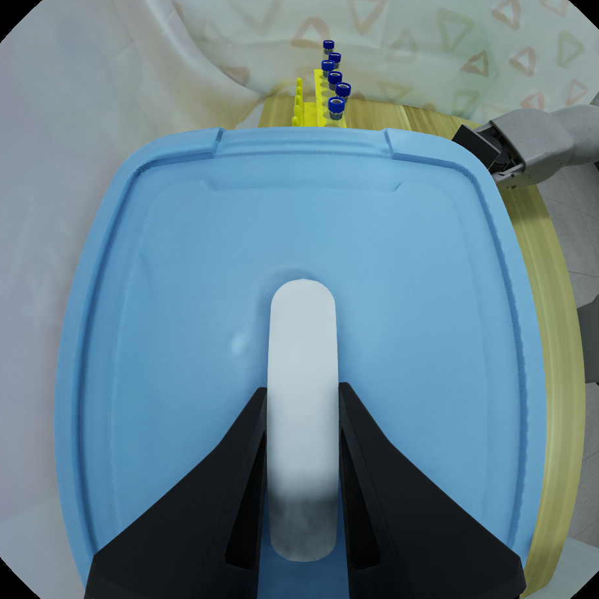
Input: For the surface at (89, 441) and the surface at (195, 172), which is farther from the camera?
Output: the surface at (195, 172)
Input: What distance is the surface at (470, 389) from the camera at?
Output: 97 mm
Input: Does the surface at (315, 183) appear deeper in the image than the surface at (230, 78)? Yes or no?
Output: no
